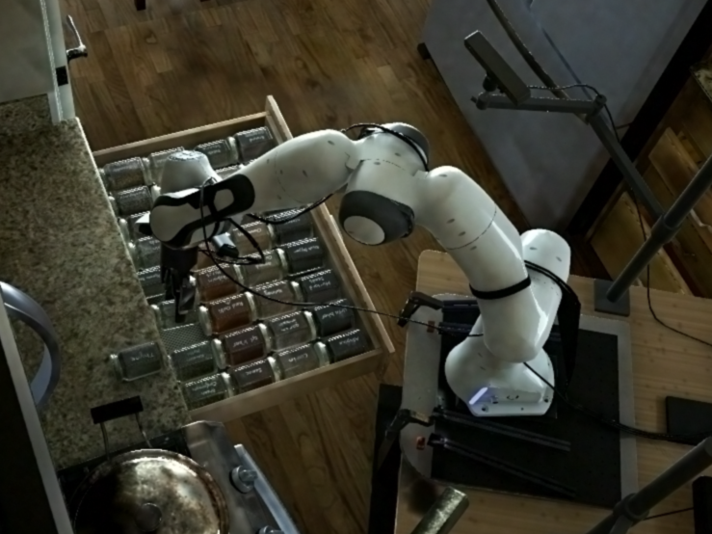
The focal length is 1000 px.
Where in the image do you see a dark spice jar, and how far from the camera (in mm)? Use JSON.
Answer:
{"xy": [320, 285], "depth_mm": 2150}

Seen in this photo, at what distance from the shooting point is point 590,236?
3304mm

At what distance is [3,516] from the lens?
0.837m

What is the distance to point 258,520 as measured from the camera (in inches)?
70.89

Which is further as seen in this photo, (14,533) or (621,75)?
(621,75)

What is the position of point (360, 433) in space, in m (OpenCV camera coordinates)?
(0.014, 0.478, 2.887)

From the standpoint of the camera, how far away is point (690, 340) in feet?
7.234

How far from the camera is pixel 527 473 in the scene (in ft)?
6.375

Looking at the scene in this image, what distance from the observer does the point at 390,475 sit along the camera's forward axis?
271.9 centimetres

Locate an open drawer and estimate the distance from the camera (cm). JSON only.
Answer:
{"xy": [308, 381], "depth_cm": 204.3}

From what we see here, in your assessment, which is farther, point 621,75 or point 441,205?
point 621,75

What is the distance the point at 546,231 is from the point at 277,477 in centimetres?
134.3

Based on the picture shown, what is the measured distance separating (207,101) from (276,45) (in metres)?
0.359

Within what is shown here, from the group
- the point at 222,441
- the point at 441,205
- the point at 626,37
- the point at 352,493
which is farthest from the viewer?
the point at 352,493

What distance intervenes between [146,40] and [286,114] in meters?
0.562

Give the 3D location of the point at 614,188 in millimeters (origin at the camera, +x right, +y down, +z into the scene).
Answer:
(805, -245, 3130)

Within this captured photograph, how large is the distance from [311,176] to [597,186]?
5.514 feet

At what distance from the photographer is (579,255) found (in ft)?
10.878

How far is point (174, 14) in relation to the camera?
11.728 ft
